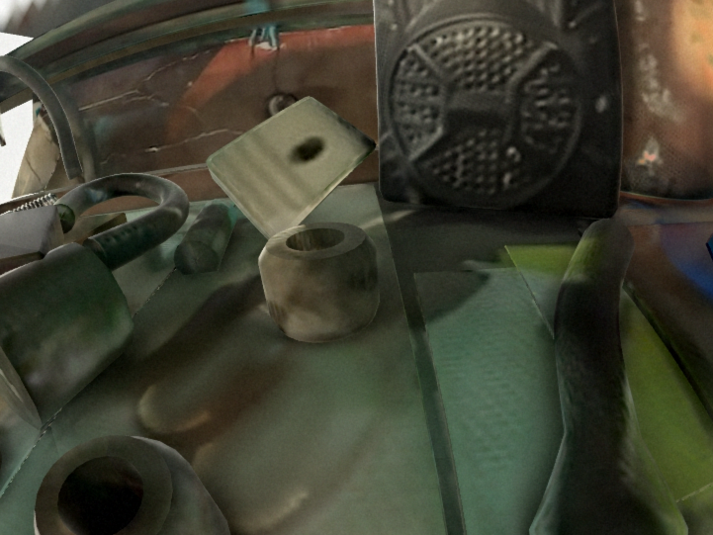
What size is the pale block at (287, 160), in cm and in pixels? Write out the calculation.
Physical size ≈ 3.9 cm
Edge pixels: (236, 205), (339, 115)
Size in pixels = √((339 - 236)² + (205 - 115)²) = 137 px
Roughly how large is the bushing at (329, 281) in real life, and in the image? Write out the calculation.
Physical size ≈ 2.2 cm
Edge pixels: (263, 286), (378, 278)
Size in pixels = √((378 - 263)² + (286 - 278)²) = 115 px
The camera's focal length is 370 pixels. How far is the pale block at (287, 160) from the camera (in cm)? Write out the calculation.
Depth = focal length · physical size / size in pixels = 370 · 3.9 / 137 = 10.5 cm
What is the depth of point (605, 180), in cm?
10.5
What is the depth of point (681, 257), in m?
0.075
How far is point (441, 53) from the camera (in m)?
0.123
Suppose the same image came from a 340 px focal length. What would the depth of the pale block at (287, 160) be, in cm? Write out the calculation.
Depth = focal length · physical size / size in pixels = 340 · 3.9 / 137 = 9.7 cm
